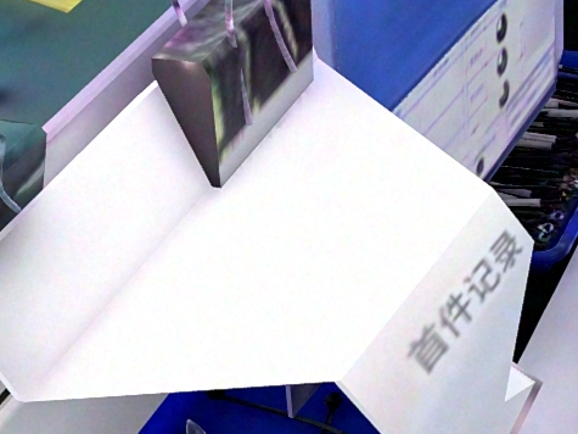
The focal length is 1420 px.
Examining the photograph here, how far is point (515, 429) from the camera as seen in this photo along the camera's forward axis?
37.1 centimetres

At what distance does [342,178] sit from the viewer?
1.094 ft

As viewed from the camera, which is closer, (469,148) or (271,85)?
(271,85)

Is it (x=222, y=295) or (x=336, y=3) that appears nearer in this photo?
(x=222, y=295)

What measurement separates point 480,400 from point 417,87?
15.0 cm

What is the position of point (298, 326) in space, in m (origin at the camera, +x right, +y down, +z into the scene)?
(0.002, 0.023, 0.295)

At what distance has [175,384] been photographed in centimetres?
28.4

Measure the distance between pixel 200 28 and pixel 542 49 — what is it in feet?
0.857

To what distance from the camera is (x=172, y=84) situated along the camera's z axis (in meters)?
0.320

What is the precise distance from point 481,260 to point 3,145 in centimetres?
10.9

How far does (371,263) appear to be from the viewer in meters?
0.309

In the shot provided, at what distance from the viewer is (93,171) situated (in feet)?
1.005

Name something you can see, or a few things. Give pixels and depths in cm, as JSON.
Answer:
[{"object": "white sheet", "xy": [94, 257], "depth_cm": 30.3}, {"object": "small binder clip", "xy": [11, 155], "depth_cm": 28.9}]

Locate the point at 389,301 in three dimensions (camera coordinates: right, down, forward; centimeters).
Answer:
(2.1, 1.8, 29.9)

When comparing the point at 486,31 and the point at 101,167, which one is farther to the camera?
the point at 486,31

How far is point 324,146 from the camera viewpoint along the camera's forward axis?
0.343 meters

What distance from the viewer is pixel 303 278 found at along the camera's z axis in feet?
1.006

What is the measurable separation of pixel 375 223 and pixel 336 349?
0.041 metres
